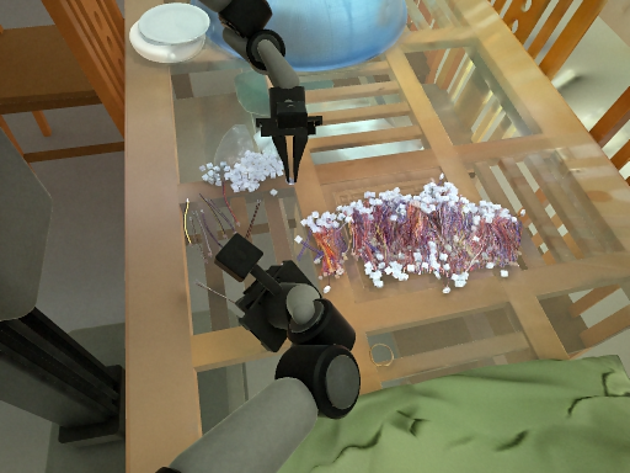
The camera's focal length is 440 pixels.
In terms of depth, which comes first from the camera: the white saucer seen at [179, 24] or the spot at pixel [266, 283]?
The spot at pixel [266, 283].
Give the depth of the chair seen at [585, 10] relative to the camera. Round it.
Around 89 centimeters.
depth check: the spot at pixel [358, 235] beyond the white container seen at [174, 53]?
No.
